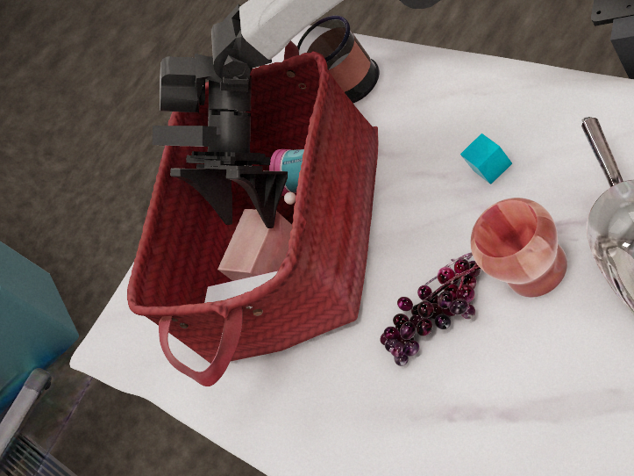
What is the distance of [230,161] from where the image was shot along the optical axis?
125.5cm

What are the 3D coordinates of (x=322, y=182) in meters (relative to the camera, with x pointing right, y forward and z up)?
(0.007, 1.227, 0.070)

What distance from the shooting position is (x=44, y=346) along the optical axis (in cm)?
266.4

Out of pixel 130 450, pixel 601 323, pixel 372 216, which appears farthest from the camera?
pixel 130 450

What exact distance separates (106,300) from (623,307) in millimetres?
1905

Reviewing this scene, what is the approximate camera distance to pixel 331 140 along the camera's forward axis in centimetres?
126.8

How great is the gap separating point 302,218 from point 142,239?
255mm

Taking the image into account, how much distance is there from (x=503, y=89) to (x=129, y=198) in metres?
1.79

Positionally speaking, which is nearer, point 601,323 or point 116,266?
point 601,323

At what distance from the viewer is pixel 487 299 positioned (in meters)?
1.16

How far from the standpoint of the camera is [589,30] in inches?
89.36

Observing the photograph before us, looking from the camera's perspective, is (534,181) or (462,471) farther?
(534,181)

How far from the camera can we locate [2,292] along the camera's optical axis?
8.238 feet

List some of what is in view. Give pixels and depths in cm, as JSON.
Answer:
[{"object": "dark purple grapes", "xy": [400, 340], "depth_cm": 117.7}, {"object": "teal cube", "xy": [476, 153], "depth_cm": 123.1}, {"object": "reddish-pink cup", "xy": [516, 238], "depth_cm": 112.9}]

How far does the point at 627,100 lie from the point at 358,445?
1.754 ft

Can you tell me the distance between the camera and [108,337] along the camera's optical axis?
1499 millimetres

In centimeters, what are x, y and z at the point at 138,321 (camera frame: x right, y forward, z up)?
(-27.2, 148.1, -12.7)

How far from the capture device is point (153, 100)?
3.11m
